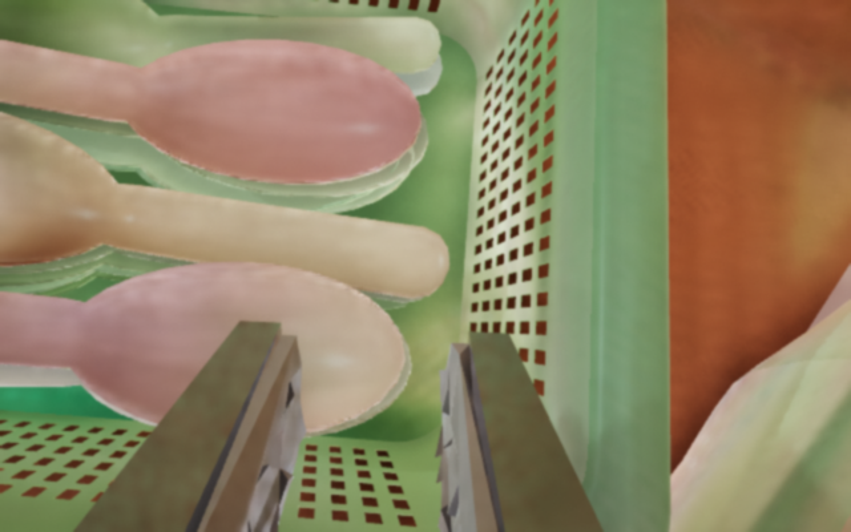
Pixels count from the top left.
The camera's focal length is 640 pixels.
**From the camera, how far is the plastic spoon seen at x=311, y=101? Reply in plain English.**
Close to 0.130 m.

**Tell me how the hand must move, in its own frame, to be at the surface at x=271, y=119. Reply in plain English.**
Travel 0.025 m left, 0.021 m up and 0.073 m forward.

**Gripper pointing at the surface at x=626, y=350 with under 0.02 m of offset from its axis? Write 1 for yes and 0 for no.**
0

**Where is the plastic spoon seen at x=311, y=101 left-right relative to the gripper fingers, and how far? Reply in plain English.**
Close to 0.016 m left.

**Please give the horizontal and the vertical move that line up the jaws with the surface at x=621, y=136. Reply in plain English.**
The offset is 0.036 m right and 0.023 m up.

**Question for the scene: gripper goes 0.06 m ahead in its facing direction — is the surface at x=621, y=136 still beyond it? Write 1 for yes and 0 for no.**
0

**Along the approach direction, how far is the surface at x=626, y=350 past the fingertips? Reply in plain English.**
Close to 0.016 m.

